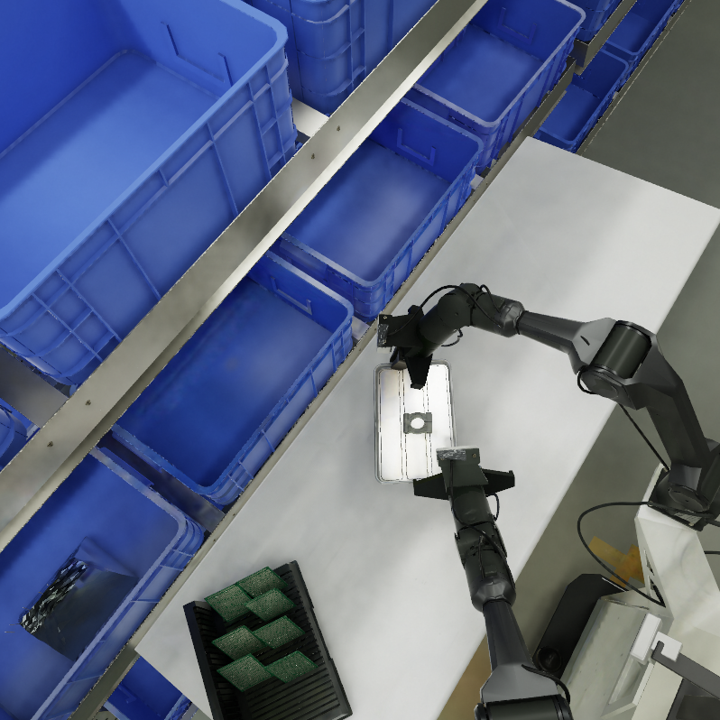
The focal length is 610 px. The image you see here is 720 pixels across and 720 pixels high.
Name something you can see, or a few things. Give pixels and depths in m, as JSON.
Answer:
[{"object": "green circuit board", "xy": [252, 670], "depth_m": 0.978}, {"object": "foil bag", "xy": [90, 569], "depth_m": 1.021}]

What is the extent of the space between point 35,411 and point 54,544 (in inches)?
23.43

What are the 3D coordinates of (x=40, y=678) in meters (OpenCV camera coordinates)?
(-0.543, 0.542, 1.042)

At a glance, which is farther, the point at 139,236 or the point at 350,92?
the point at 350,92

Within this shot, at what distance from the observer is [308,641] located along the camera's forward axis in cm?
100.7

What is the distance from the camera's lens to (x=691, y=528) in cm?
103.9

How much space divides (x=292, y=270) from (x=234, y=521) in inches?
19.13

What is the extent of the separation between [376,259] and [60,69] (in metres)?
0.713

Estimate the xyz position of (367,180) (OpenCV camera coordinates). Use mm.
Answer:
(19, -419, 1439)

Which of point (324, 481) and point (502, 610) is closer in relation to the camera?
point (502, 610)

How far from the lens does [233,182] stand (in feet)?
2.323

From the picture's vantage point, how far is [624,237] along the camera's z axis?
4.361 feet

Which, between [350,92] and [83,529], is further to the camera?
[83,529]

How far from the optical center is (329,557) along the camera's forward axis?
43.31 inches

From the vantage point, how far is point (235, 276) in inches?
32.05

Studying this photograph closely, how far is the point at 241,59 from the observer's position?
726 millimetres

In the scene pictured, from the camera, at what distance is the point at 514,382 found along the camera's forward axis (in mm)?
1208

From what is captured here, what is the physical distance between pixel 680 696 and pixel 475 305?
720 millimetres
